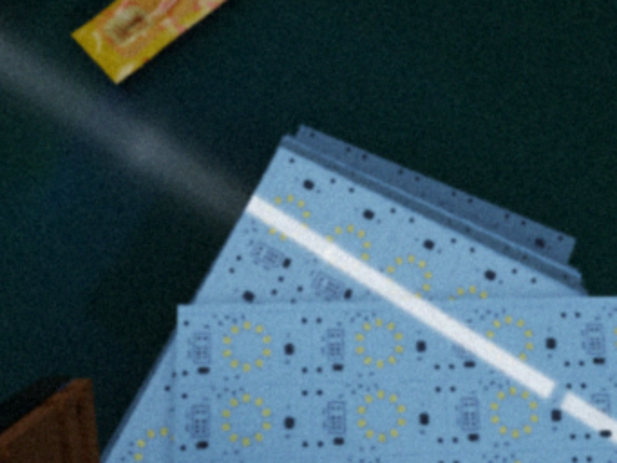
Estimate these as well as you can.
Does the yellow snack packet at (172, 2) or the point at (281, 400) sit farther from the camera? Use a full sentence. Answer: For the yellow snack packet at (172, 2) versus the point at (281, 400), the deeper object is the yellow snack packet at (172, 2).
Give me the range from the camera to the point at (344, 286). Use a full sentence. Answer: The distance from the camera to the point at (344, 286) is 10.1 inches.
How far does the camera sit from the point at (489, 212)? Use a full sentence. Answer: The distance between the lens and the point at (489, 212) is 11.8 inches.
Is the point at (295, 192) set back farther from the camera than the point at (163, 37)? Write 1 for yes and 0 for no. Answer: 0
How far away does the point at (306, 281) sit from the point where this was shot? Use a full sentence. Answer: The point at (306, 281) has a depth from the camera of 10.1 inches.
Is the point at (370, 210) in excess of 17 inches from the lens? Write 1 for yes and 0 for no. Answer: 0
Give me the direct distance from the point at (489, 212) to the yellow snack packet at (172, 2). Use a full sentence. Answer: The Euclidean distance from the point at (489, 212) to the yellow snack packet at (172, 2) measures 10.1 inches.
